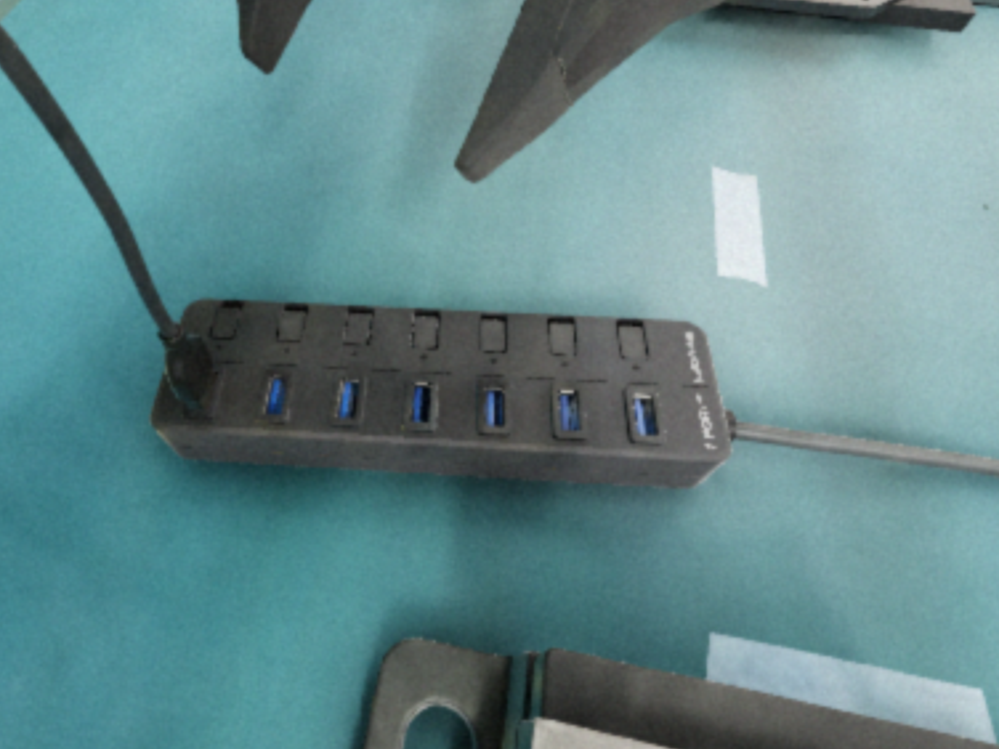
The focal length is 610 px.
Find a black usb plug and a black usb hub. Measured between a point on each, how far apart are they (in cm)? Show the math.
Black usb plug: at (192, 378), depth ≈ 15.8 cm
Black usb hub: at (641, 405), depth ≈ 17.9 cm
Offset in the image plane ≈ 12.4 cm
Depth offset = 17.9 − 15.8 = 2.1 cm
Total distance = √(offset in the image plane² + depth offset²) = √(12.4² + 2.1²) = 12.6 cm
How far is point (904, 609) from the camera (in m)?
0.170
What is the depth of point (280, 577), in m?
0.174
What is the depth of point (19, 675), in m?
0.162
